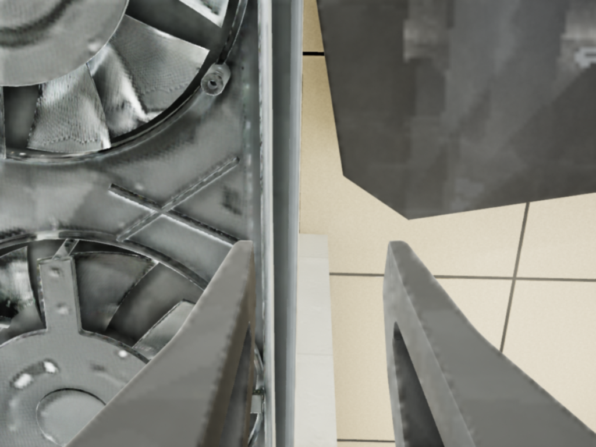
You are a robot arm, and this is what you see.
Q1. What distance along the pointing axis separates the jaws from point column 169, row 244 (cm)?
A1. 2.6 centimeters or so.

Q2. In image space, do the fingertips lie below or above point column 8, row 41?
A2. In the 2D image, the fingertips are below point column 8, row 41.

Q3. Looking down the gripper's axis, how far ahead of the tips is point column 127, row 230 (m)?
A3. Estimated 0.027 meters.

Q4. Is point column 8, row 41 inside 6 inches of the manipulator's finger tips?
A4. yes

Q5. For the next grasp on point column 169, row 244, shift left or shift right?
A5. Pretty sure it's left.

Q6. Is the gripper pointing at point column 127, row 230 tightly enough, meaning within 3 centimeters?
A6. no

